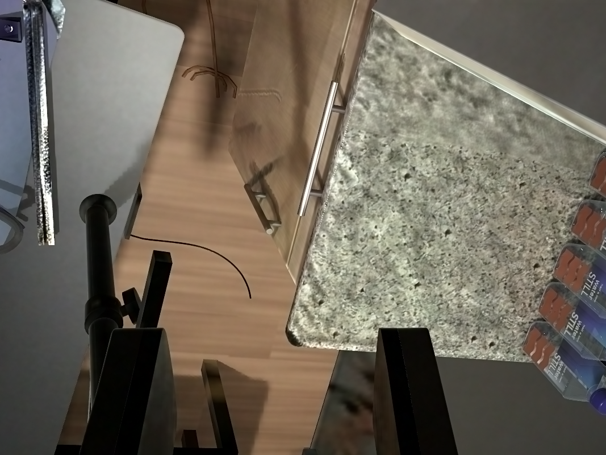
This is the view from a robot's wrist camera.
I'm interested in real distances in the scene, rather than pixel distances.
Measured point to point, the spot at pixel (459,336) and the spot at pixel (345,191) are 330 millimetres apart.
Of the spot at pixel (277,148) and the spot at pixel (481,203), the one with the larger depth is the spot at pixel (277,148).
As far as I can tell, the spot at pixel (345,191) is 1019 millimetres from the camera.
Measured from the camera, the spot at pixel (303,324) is 1094 millimetres away.
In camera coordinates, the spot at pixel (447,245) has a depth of 1100 millimetres.
